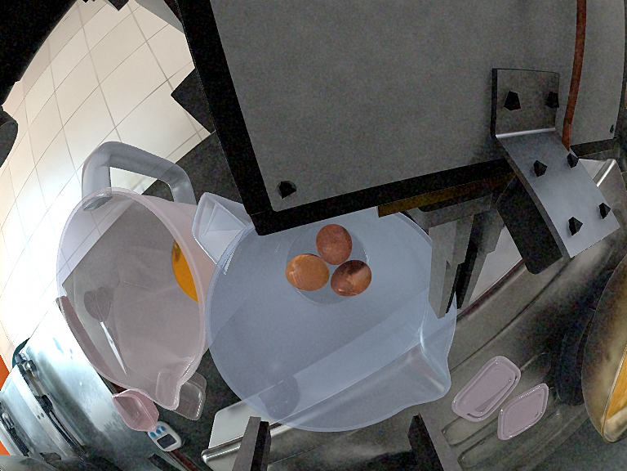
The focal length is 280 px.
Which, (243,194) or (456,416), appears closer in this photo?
(243,194)

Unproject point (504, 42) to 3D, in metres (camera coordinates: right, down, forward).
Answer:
(0.045, -0.045, 0.044)

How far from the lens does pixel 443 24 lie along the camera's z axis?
0.041m

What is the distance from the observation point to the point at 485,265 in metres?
0.280

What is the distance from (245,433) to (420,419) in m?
0.064

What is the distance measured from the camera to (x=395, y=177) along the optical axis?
0.203ft

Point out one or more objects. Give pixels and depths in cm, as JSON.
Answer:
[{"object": "white digital timer", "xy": [169, 432], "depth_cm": 36.9}, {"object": "small clear plastic container", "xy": [128, 404], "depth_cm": 36.7}, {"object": "plastic jug", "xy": [129, 325], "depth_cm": 20.1}, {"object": "clear lid", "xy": [523, 417], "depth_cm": 24.1}, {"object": "brown egg", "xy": [340, 245], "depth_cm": 29.8}]

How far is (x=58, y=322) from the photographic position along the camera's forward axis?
388 millimetres

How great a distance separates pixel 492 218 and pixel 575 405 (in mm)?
465

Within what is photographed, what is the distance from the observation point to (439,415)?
0.247 m

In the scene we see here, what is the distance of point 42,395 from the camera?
0.385 m

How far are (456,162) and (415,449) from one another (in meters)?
0.097

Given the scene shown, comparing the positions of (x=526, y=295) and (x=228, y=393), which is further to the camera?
(x=228, y=393)

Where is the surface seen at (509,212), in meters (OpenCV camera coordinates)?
(0.052, -0.006, 0.062)

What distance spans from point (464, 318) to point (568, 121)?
0.229m

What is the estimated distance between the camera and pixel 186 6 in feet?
0.110

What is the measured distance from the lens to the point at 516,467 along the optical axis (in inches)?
9.81

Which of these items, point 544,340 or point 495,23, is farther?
point 544,340
